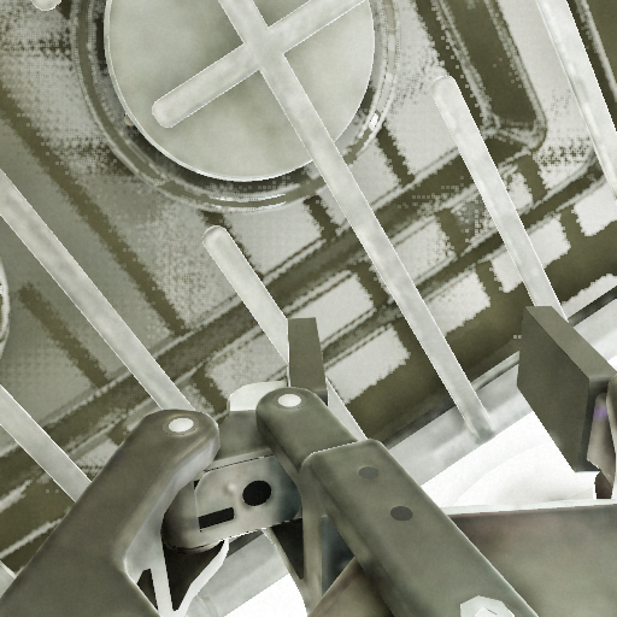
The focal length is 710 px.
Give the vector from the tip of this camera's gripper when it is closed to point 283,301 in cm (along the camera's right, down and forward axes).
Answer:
(-3.8, -1.2, 15.5)

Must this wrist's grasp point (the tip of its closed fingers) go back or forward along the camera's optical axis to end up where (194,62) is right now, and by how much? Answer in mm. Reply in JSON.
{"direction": "forward", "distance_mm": 99}

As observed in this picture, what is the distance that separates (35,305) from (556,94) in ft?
0.83

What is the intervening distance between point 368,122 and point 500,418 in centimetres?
14.7

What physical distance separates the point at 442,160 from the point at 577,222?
69 millimetres

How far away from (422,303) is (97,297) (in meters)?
0.13

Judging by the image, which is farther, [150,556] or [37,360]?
[37,360]

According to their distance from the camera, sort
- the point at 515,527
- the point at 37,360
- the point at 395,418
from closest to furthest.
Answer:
the point at 515,527, the point at 37,360, the point at 395,418

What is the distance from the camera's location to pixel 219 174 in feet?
0.95

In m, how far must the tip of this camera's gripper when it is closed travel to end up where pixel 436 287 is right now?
0.16

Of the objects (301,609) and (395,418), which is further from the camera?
(301,609)

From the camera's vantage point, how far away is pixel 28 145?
295 millimetres

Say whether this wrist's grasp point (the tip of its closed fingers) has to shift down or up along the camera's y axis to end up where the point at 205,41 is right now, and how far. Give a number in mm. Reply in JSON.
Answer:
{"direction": "up", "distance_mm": 111}

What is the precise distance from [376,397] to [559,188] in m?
0.13

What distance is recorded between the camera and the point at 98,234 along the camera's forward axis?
313 mm

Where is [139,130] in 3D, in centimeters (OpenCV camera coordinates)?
(-7.1, -7.4, 29.9)

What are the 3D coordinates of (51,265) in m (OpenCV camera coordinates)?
(-0.091, -0.015, 0.253)

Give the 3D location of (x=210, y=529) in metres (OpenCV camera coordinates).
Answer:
(-0.017, 0.037, 0.120)

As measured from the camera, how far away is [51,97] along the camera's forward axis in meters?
0.29

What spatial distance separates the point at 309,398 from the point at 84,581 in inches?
1.99

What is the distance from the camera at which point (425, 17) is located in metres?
0.32

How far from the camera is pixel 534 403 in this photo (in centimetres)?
16.4

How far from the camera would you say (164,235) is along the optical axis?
0.32 m

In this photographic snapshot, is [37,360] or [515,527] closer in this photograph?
[515,527]

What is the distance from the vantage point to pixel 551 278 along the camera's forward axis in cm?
34.1

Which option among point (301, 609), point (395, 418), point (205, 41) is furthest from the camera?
point (301, 609)

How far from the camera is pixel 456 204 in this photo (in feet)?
1.08
